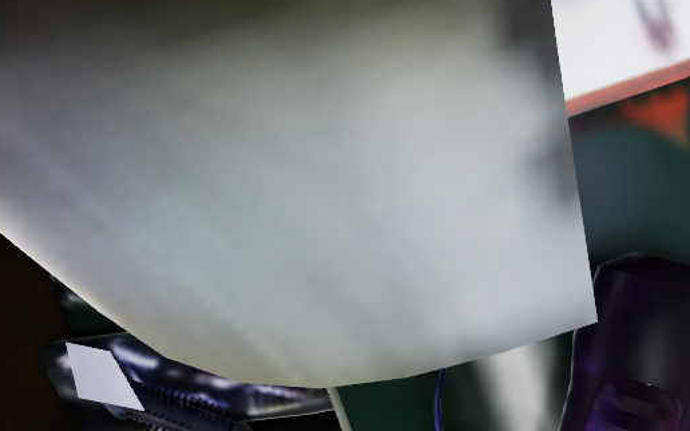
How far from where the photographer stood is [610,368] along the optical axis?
0.523ft

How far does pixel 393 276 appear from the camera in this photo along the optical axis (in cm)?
10.7

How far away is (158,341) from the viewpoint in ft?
0.431

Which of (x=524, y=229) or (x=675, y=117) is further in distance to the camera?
(x=675, y=117)

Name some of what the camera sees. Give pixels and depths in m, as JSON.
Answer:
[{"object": "brush", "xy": [195, 419], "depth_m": 0.702}]

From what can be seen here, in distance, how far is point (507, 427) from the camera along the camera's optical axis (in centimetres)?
19.4

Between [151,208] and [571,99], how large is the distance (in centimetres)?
12.6

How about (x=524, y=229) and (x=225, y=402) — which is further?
(x=225, y=402)

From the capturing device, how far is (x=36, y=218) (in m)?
0.127

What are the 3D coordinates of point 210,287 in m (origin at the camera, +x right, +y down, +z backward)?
(-0.026, 0.015, -0.119)

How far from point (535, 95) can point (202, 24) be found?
0.205ft

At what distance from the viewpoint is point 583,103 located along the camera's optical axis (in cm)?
18.2

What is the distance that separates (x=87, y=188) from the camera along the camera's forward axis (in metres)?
0.121

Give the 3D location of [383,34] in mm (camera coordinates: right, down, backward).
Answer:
(8, -34, -109)

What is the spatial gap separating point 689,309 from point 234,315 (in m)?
0.131

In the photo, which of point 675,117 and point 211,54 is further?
point 675,117

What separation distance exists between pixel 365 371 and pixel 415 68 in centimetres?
5.9

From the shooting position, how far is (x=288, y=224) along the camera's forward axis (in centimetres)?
11.3
